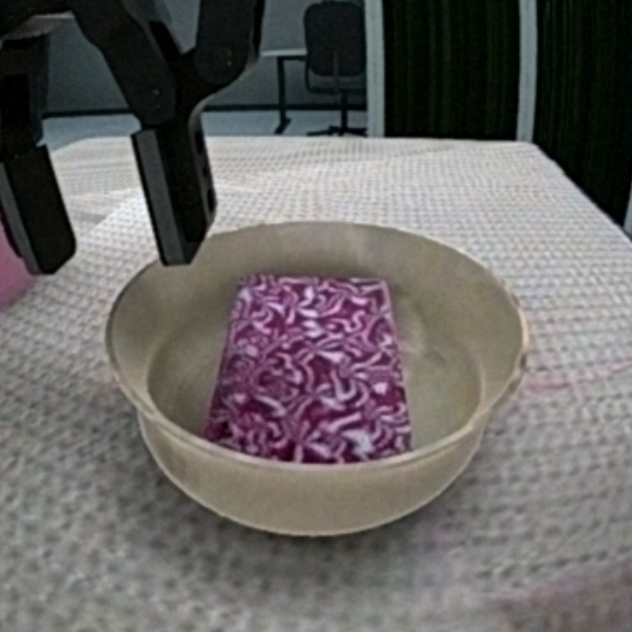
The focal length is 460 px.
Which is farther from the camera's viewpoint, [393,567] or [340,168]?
[340,168]

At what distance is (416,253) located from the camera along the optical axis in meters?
0.169

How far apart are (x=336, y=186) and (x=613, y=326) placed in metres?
0.255

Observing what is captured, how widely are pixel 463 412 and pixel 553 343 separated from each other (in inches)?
3.31

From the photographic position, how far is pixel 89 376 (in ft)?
0.572

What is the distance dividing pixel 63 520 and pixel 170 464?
0.047 metres

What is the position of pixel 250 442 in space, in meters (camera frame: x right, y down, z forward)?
(-0.016, 0.035, 0.124)

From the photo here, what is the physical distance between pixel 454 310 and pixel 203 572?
11.3 cm

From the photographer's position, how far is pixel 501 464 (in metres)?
0.147

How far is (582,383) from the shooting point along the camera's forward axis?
0.176 metres

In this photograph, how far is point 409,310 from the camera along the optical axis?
0.180 metres

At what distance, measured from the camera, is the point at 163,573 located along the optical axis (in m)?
0.111

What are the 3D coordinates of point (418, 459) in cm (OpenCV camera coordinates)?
(2.0, 2.8, 8.6)

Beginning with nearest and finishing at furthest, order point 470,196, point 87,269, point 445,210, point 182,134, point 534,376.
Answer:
point 182,134 < point 534,376 < point 87,269 < point 445,210 < point 470,196

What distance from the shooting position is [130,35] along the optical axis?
3.16 inches

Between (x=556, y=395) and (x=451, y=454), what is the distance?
9.3cm

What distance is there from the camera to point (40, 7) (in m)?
0.076

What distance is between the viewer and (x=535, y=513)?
0.424 ft

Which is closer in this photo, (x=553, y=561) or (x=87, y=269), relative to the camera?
(x=553, y=561)

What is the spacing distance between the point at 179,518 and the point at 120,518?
18 mm

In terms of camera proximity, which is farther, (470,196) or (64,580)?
(470,196)

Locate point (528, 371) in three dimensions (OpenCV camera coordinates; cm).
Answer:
(9.1, 2.8, 18.5)

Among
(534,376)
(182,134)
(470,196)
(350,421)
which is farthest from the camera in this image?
(470,196)
